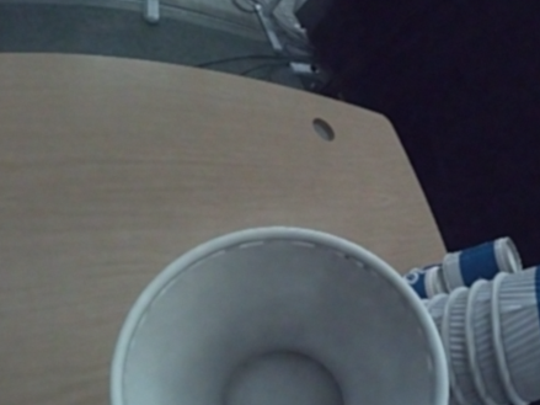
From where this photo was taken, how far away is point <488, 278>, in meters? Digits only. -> 0.331
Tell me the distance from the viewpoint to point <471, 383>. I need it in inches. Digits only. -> 4.8
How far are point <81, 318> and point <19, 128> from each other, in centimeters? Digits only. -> 20.0
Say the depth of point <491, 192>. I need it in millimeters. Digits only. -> 1320
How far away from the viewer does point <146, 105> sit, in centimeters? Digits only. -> 36.2
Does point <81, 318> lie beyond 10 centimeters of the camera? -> yes
